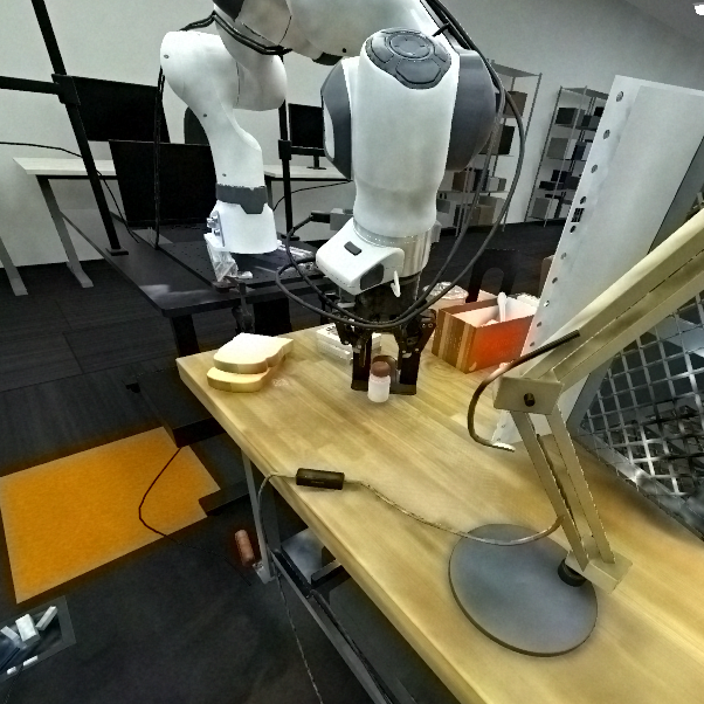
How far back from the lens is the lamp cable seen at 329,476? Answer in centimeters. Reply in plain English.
Along the camera's viewing axis, the lamp cable seen at 329,476 is 46.6 cm out.
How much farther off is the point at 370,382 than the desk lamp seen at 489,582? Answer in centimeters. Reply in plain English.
Subtracting the depth of the desk lamp seen at 489,582 from that of the point at 370,382 gives 31.7 cm.
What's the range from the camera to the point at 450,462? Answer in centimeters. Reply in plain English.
The camera is separated from the point at 450,462 by 51.8 cm.
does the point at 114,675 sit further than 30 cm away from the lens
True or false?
true
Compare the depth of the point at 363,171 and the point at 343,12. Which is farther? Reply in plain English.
Given the point at 363,171 and the point at 343,12, the farther one from the lens is the point at 343,12.
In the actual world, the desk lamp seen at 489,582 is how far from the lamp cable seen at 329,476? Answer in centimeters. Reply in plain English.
Going straight from the desk lamp seen at 489,582 to the lamp cable seen at 329,476 covers 22.3 cm.
